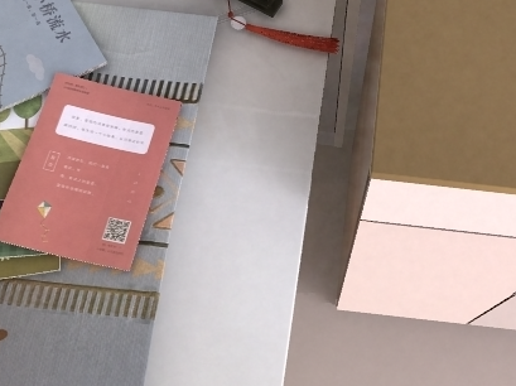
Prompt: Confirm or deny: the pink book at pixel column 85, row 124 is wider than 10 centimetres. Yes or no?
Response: Yes.

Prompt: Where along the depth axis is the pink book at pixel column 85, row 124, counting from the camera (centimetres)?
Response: About 93.0 centimetres.

